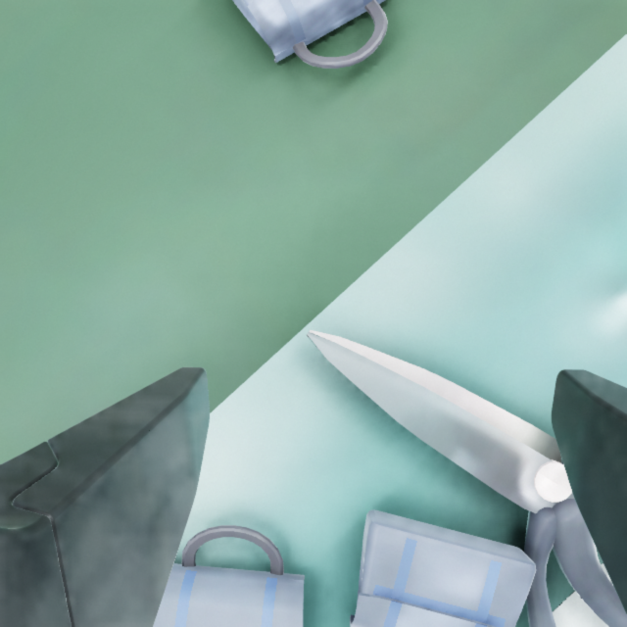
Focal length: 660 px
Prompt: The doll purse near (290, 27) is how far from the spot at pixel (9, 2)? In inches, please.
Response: It's about 3.6in.

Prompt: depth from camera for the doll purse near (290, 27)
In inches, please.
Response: Roughly 7.5in.

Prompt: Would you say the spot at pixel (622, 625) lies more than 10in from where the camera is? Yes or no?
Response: no

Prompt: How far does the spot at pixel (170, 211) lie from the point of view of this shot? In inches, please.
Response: 7.9in or so.

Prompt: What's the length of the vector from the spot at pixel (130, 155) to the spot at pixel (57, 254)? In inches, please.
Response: Close to 1.5in.

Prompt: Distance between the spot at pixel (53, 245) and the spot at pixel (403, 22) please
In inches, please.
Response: They're about 5.0in apart.

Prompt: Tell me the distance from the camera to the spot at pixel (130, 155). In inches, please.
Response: Around 8.0in.

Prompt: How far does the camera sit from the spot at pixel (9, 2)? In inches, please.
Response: The camera is 8.1in from the spot at pixel (9, 2).

